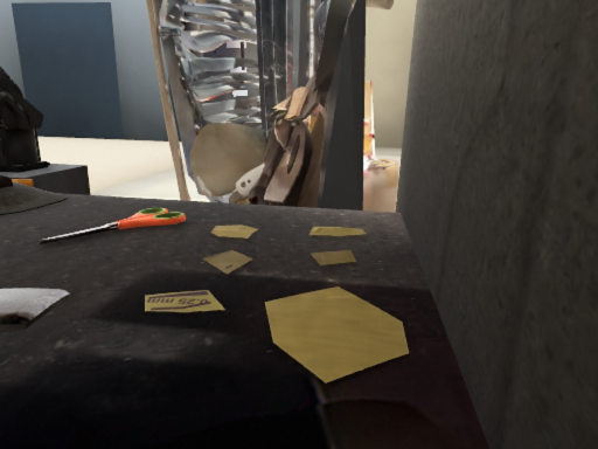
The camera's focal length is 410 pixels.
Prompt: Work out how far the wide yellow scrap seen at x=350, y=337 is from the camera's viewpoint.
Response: 18.2 cm.

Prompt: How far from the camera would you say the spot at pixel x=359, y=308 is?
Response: 21.0 cm.

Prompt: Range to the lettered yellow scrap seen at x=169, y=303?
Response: 21.1 cm.

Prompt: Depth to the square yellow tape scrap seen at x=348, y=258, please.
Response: 28.1 cm.

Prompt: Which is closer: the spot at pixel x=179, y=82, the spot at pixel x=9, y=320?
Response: The spot at pixel x=9, y=320.

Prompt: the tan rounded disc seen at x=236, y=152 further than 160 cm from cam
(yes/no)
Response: No.

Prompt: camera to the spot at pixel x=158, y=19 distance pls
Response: 71.4 cm.

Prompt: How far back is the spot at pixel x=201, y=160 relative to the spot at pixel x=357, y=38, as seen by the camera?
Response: 19.3 cm.

